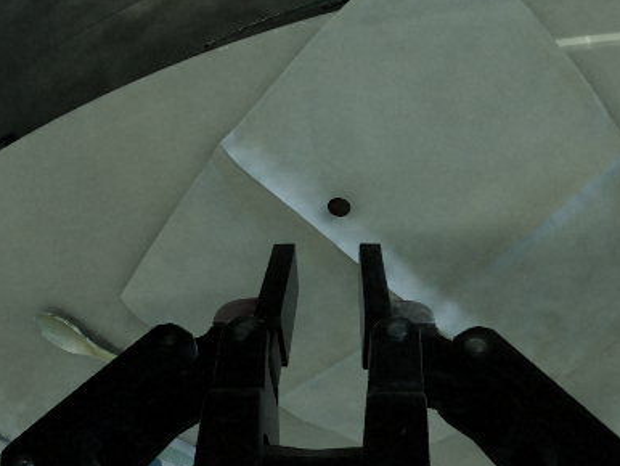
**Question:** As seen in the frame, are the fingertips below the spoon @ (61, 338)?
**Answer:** No.

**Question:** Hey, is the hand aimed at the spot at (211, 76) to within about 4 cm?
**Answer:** no

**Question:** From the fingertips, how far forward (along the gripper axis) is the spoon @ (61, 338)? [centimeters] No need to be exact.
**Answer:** Close to 5 cm.

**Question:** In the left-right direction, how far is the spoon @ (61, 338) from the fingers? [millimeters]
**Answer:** Close to 199 mm to the left.

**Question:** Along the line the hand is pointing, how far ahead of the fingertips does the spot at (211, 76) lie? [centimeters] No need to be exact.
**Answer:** The spot at (211, 76): 4 cm.

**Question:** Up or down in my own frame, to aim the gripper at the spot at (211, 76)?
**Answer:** It's up in the gripper's frame.

